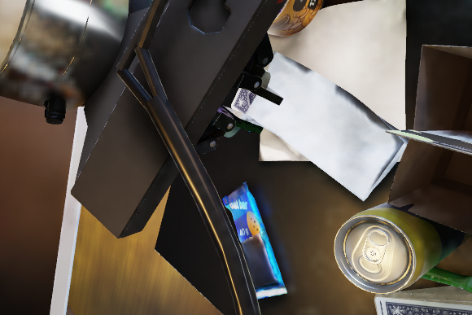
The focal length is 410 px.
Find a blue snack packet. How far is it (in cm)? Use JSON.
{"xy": [264, 277], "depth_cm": 51.1}
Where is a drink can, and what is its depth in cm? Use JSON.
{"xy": [400, 238], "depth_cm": 26.7}
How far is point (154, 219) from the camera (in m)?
1.91
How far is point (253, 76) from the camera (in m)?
0.30
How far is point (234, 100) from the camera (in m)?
0.53
